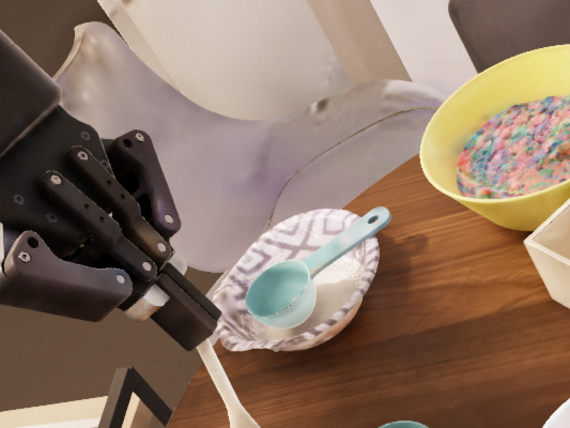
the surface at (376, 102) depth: 224.6 cm
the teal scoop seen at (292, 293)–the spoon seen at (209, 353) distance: 37.1 cm
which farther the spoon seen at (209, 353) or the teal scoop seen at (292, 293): the teal scoop
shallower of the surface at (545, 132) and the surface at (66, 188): the surface at (66, 188)
